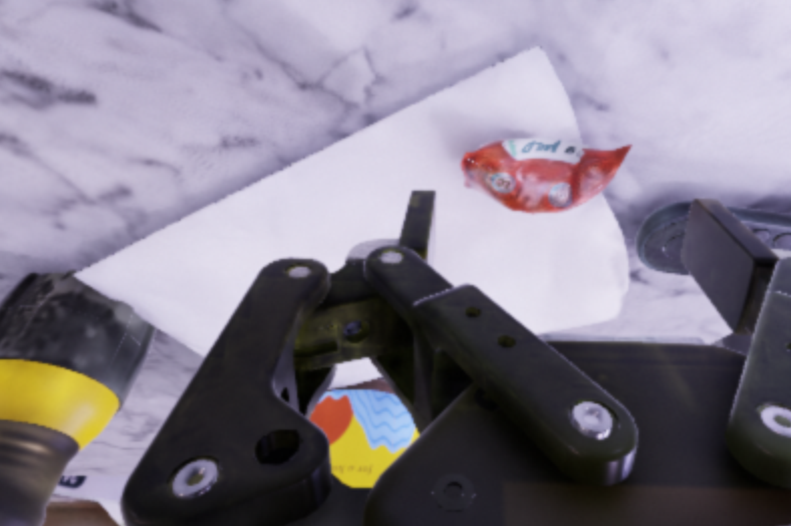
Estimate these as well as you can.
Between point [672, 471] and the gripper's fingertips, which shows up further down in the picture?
Point [672, 471]
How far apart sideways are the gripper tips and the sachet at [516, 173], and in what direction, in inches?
0.4 inches left
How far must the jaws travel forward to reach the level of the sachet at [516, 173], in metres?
0.015 metres
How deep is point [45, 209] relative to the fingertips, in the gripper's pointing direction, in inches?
1.8 inches
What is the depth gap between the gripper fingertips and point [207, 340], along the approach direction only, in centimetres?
7.0 centimetres
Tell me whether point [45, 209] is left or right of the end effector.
Left
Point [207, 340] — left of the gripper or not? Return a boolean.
True
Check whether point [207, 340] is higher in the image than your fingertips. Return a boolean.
False
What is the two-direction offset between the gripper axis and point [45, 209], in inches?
7.8 inches left and 0.8 inches down
